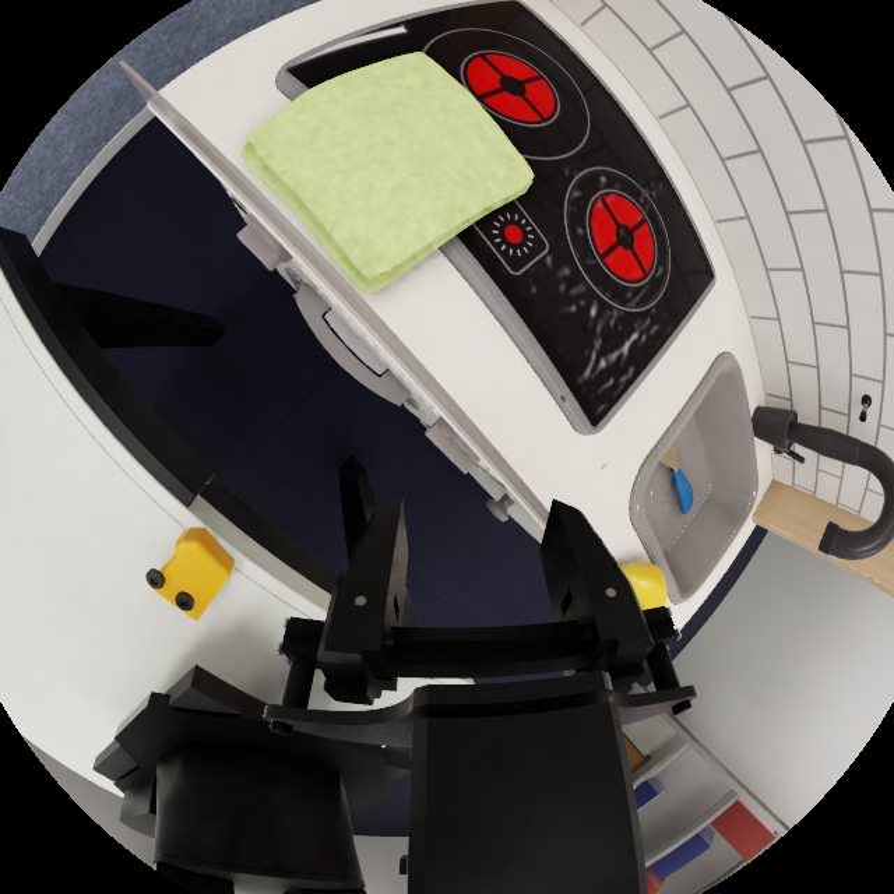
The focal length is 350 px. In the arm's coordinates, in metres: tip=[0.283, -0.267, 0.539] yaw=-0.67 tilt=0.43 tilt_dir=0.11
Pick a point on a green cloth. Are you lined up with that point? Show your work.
Green cloth: at (386, 130)
Spot straight below the gripper: (354, 378)
Error right in the image ≈ -0.021 m (measured in the arm's xy plane; from this camera angle, the point appears right of the landing spot)
Error up in the image ≈ 0.160 m
Image right, in the arm's axes = (cos(yaw), sin(yaw)) = (cos(-0.67), sin(-0.67)) = (0.784, -0.621)
Image up, in the arm's axes = (-sin(yaw), cos(yaw)) = (0.621, 0.784)
Move = error right × image right + error up × image up = -0.021 × (0.784, -0.621) + 0.160 × (0.621, 0.784) = (0.083, 0.138) m
Goal = tip + move = (0.283, -0.267) + (0.083, 0.138) = (0.366, -0.129) m
Length of the move = √(0.083² + 0.138²) = 0.161 m
Lined up (within 0.02 m)? 0.161 ≥ 0.02, so no
